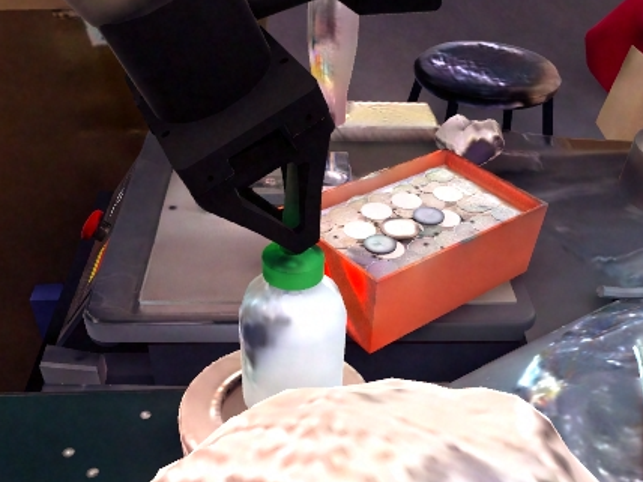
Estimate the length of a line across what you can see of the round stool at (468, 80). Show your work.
Real size ≈ 28.0 cm
Edges: (413, 73), (555, 93)
Size in pixels = √((555 - 413)² + (93 - 73)²) = 143 px
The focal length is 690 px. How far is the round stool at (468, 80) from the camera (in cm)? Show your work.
Distance = focal length × real size / size in pixels = 690 × 28.0 / 143 = 135.1 cm
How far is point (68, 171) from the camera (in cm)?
111.5
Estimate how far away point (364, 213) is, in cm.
57.3
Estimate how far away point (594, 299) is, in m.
0.61
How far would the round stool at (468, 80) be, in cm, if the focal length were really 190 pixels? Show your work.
Distance = focal length × real size / size in pixels = 190 × 28.0 / 143 = 37.2 cm
